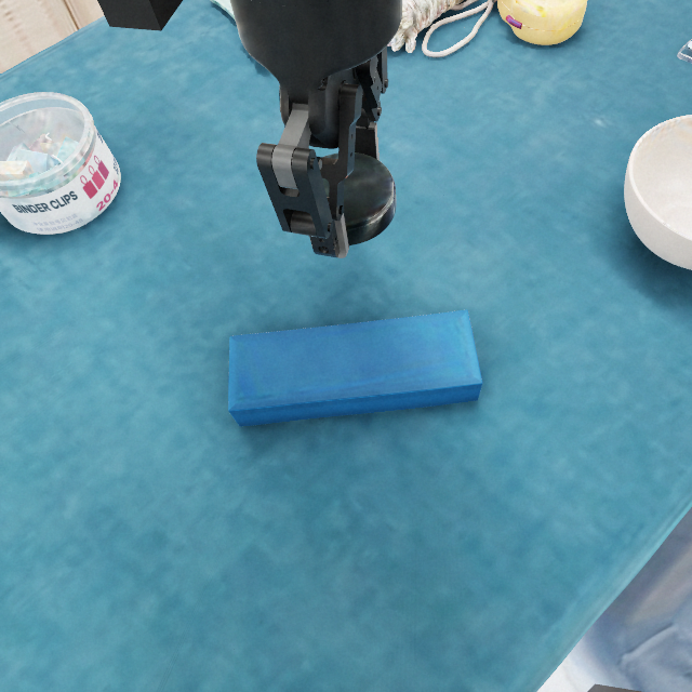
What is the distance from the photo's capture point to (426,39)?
54.9 centimetres

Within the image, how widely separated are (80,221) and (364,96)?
278mm

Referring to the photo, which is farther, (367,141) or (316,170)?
(367,141)

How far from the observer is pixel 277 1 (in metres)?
0.221

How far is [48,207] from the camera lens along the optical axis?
0.451 m

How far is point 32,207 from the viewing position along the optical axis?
1.473 ft

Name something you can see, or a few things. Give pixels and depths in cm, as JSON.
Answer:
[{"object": "clear round tub", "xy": [96, 183], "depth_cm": 46.7}, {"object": "blue box", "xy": [394, 350], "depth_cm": 36.9}]

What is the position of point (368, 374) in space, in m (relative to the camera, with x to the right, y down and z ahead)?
(0.014, 0.018, 0.363)

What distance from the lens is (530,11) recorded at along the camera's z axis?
1.691ft

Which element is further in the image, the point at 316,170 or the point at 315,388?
the point at 315,388

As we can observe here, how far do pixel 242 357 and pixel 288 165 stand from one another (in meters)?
0.156

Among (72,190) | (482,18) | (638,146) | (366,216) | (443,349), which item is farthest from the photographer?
(482,18)

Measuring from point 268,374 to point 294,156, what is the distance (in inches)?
6.21

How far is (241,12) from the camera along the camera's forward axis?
0.776 feet

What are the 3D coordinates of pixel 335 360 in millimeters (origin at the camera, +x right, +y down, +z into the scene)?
(-7, 9, 370)

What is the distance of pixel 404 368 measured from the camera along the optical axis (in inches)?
14.29

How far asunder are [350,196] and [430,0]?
1.000 ft

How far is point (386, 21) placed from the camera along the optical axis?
24.1 centimetres
